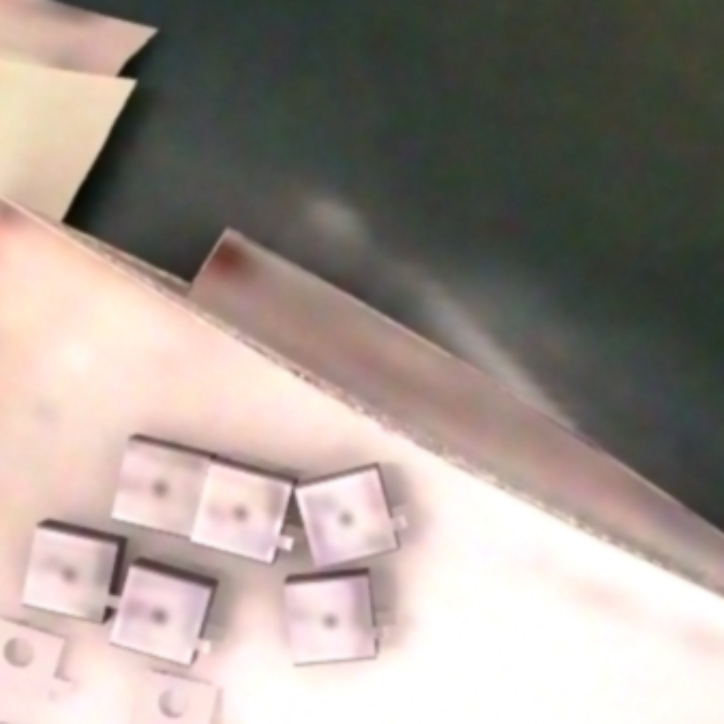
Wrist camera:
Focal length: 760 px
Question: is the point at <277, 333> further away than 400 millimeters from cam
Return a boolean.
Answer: False

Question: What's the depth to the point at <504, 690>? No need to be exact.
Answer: 15 centimeters.

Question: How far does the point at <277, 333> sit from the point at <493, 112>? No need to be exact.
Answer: 9 centimeters.

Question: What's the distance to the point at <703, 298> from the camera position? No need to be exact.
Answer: 19 centimeters.

